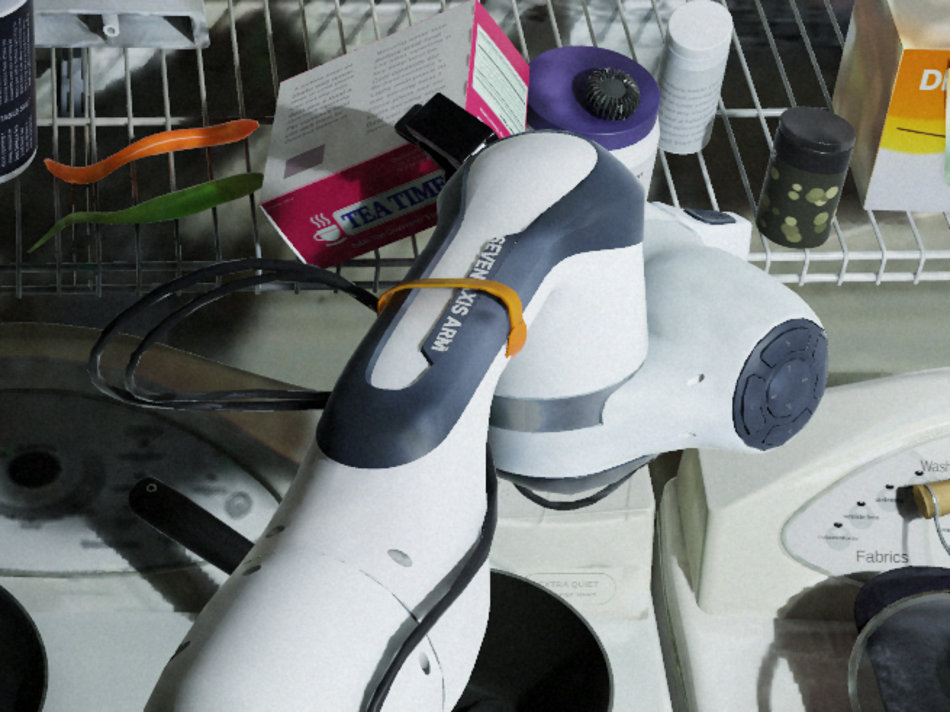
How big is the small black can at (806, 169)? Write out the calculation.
Physical size ≈ 9.2 cm
Edges: (787, 247), (822, 109)
Size in pixels = √((822 - 787)² + (247 - 109)²) = 142 px
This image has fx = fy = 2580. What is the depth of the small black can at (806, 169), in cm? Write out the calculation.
Depth = focal length · physical size / size in pixels = 2580 · 9.2 / 142 = 167.2 cm
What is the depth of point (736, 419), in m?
1.25
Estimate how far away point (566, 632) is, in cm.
168.7
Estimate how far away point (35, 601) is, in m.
1.80
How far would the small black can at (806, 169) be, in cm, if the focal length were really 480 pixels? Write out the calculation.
Depth = focal length · physical size / size in pixels = 480 · 9.2 / 142 = 31.1 cm
